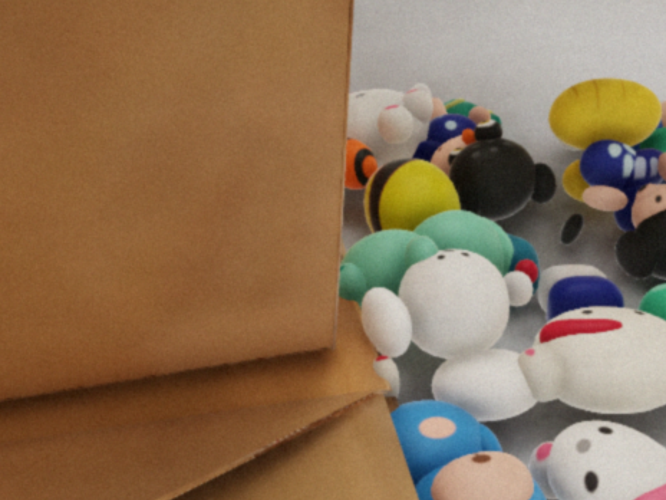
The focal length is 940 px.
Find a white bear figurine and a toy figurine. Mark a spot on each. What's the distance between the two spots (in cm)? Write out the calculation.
White bear figurine: at (490, 385), depth ≈ 25.5 cm
Toy figurine: at (633, 492), depth ≈ 22.4 cm
Difference in the image plane ≈ 3.4 cm
Depth difference = 25.5 − 22.4 = 3.1 cm
Total distance = √(difference in the image plane² + depth difference²) = √(3.4² + 3.1²) = 4.6 cm
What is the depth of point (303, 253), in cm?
23.9
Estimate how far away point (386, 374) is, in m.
0.26
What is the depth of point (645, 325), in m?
0.26
